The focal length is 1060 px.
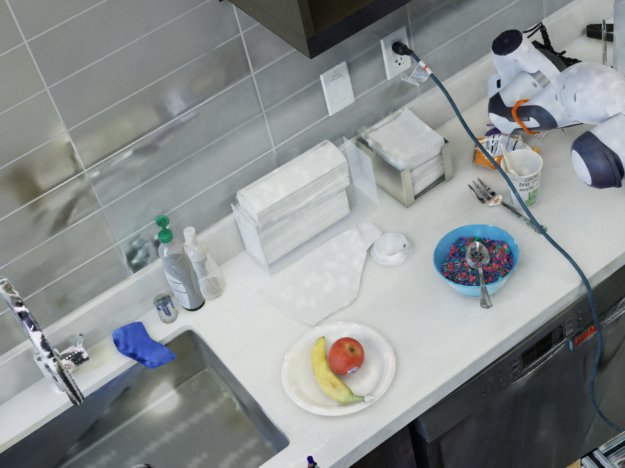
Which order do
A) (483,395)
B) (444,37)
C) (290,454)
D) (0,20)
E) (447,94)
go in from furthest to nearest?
(444,37) → (447,94) → (483,395) → (290,454) → (0,20)

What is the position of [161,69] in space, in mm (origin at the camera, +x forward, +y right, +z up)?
(2029, -289, 316)

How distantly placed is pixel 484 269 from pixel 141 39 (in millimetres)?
826

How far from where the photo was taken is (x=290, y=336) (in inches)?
86.67

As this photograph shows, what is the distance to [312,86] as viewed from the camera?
228.3 cm

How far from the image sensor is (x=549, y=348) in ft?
7.21

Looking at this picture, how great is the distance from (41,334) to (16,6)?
1.876 feet

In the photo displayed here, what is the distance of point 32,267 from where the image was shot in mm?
2099

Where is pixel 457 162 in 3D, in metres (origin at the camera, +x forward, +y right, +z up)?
(2.472, 0.339, 0.167)

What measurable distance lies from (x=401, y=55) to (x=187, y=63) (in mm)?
527

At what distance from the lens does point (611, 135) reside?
1.79 m

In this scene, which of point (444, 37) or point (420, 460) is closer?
point (420, 460)

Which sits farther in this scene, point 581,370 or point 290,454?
point 581,370

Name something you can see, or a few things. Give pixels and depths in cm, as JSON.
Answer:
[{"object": "clear holder", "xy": [362, 183], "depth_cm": 233.9}, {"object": "square napkin", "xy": [392, 136], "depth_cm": 238.2}, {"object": "silver fork", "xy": [495, 200], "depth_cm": 235.4}, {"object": "folded paper towels", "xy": [268, 192], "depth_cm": 222.8}, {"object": "dish soap bottle", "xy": [174, 261], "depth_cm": 219.1}, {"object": "white paper sheet", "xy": [313, 295], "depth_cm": 226.3}]

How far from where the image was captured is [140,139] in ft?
6.85

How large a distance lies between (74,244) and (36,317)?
17.8 cm

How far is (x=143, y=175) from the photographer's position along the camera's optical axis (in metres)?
2.14

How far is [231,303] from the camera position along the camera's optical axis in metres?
2.30
